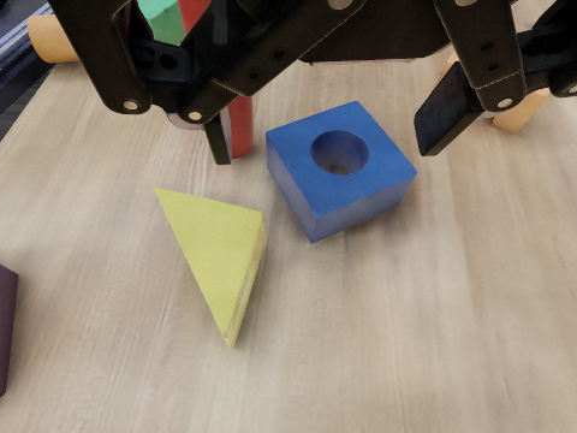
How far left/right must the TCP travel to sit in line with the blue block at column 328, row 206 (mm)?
11 millimeters to the right
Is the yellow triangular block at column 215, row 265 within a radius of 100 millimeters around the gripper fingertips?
yes
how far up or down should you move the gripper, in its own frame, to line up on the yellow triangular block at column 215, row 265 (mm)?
50 millimeters down
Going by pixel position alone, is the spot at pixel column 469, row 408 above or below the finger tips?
below
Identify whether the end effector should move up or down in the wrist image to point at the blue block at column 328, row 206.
down
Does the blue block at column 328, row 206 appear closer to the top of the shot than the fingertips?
no
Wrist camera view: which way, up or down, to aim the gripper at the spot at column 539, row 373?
down
